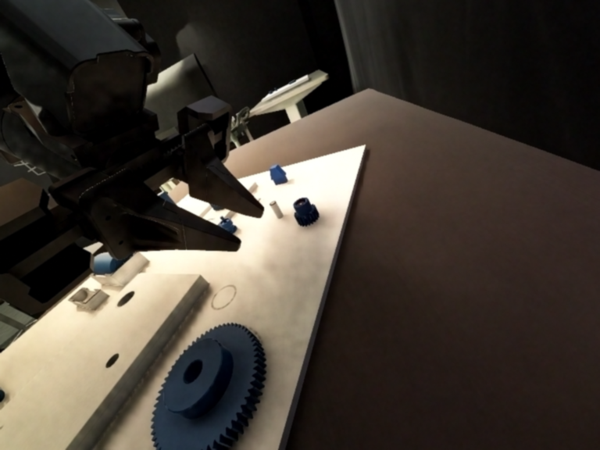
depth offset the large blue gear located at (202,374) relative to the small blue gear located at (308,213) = -96 millimetres
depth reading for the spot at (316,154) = 373 millimetres
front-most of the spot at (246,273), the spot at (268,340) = The spot at (268,340)
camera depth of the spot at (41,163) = 140 millimetres
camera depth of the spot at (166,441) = 103 millimetres
